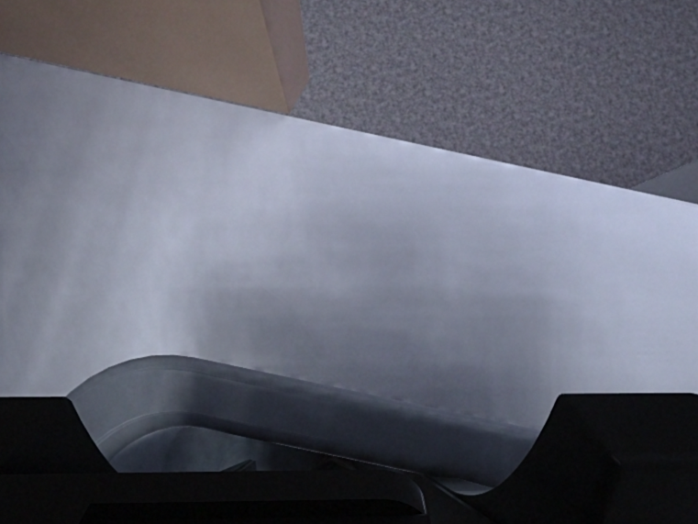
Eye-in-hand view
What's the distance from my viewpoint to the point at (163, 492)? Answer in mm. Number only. 36
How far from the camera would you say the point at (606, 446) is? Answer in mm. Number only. 43
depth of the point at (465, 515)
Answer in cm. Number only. 8.1
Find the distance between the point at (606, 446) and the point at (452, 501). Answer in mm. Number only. 55
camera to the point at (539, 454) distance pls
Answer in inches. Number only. 2.2
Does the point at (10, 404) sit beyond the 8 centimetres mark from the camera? nope
